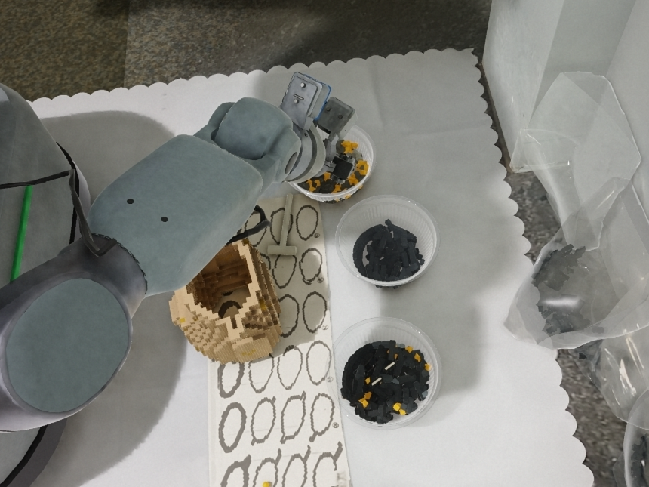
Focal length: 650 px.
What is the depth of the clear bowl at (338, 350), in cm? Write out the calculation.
Real span ≈ 14.7 cm
Edge pixels: (325, 373), (442, 373)
Span in pixels = 442 − 325 = 117 px
Depth = focal length × real span ÷ span in pixels = 650 × 14.7 ÷ 117 = 81.7 cm
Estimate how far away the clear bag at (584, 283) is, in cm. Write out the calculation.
Real span ≈ 21.4 cm
Edge pixels: (535, 344), (644, 212)
Span in pixels = √((644 − 535)² + (344 − 212)²) = 171 px
Depth = focal length × real span ÷ span in pixels = 650 × 21.4 ÷ 171 = 81.3 cm
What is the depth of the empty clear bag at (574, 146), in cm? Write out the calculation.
Real span ≈ 13.8 cm
Edge pixels: (542, 98), (601, 186)
Span in pixels = √((601 − 542)² + (186 − 98)²) = 106 px
Depth = focal length × real span ÷ span in pixels = 650 × 13.8 ÷ 106 = 84.6 cm
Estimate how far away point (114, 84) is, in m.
1.179
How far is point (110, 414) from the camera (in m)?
0.877
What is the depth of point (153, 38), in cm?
123.2
